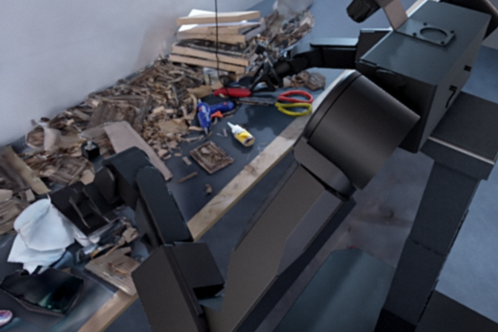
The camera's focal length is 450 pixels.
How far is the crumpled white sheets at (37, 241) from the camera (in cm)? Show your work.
Real span ≈ 12.1 cm
Edge pixels: (19, 215), (52, 263)
Apparent span = √((52 − 19)² + (263 − 215)²) = 58 px
Depth = focal length × real span / apparent span = 450 × 12.1 / 58 = 93.9 cm
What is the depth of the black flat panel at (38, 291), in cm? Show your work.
Real span ≈ 8.8 cm
Edge pixels: (32, 311), (48, 266)
Apparent span = √((48 − 32)² + (311 − 266)²) = 48 px
Depth = focal length × real span / apparent span = 450 × 8.8 / 48 = 82.5 cm
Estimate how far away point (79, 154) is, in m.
1.17
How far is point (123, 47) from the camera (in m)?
1.42
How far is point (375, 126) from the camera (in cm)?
52.8
